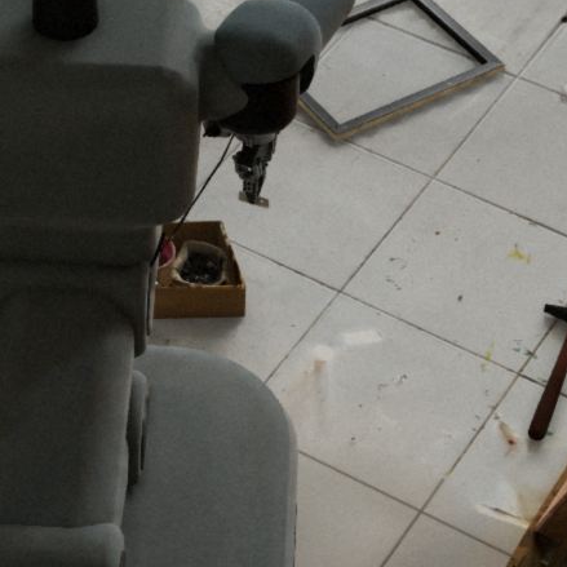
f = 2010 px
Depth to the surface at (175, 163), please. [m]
2.2 m

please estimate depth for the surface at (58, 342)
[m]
2.3 m

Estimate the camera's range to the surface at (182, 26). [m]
2.2 m

